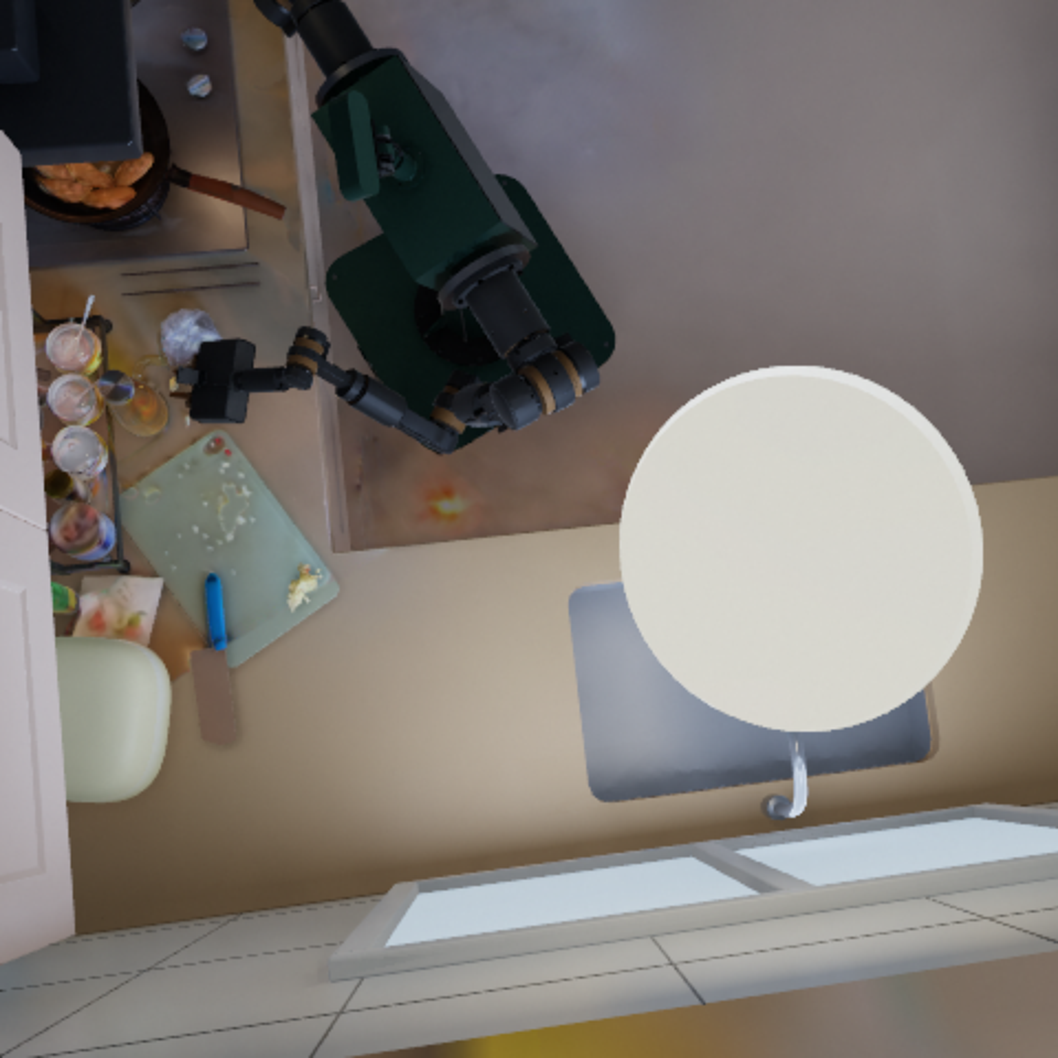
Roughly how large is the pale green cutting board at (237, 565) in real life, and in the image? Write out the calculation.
Actual size ≈ 36.4 cm
Edges: (164, 465), (286, 631)
Apparent size = sqrt((286 - 164)^2 + (631 - 465)^2) = 206 px
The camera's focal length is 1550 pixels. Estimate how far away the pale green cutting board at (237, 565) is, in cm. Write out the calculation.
Depth = focal length * actual size / apparent size = 1550 * 36.4 / 206 = 273.9 cm
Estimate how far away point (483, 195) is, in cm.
244.0
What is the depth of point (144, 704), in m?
2.490
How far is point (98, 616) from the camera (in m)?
2.658
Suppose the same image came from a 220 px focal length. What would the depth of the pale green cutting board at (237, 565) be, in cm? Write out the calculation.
Depth = focal length * actual size / apparent size = 220 * 36.4 / 206 = 38.9 cm
